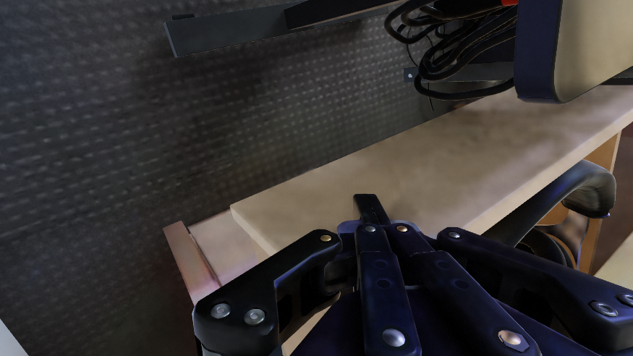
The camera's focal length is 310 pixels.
(1) Which is nearest the camera out of the spot at pixel (304, 164) and the spot at pixel (532, 2)? Format: JSON
Solution: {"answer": "spot at pixel (532, 2)"}
(2) Based on this photo, what's the distance between the spot at pixel (222, 176) and the spot at pixel (163, 102)? I need it in centimeters. No need to be exact. Format: JSON
Solution: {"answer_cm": 23}
(3) Verify: the spot at pixel (324, 197) has smaller depth from the camera than the spot at pixel (222, 176). Format: JSON
Solution: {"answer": true}
(4) What's the distance from my viewpoint to the spot at pixel (82, 68)? I need it in centimeters. No need to be exact. Format: JSON
Solution: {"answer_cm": 61}
(5) Give me the range from the camera to the spot at pixel (163, 102). I need it in centimeters. No need to be exact. Format: JSON
Solution: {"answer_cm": 70}
(6) What's the range from the camera to the spot at pixel (394, 56)? I need it in centimeters. No need to be exact. Format: JSON
Solution: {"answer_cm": 105}
(7) Length of the straight line joining the spot at pixel (304, 164) and the spot at pixel (324, 197)? I need it in centimeters. No need to be exact. Format: JSON
Solution: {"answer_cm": 74}
